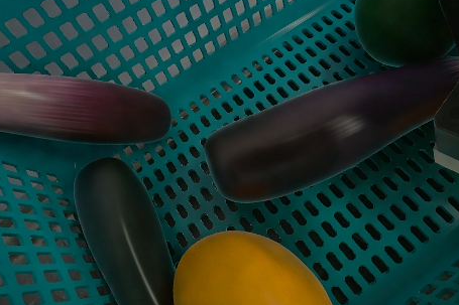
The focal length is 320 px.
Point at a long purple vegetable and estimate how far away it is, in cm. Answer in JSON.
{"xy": [27, 113], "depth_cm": 15.6}
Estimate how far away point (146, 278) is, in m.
0.160
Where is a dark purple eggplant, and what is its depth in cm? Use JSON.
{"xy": [242, 167], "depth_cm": 15.7}
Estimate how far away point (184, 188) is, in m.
0.218
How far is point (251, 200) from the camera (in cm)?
17.0
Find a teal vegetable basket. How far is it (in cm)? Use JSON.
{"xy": [2, 7], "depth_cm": 15.9}
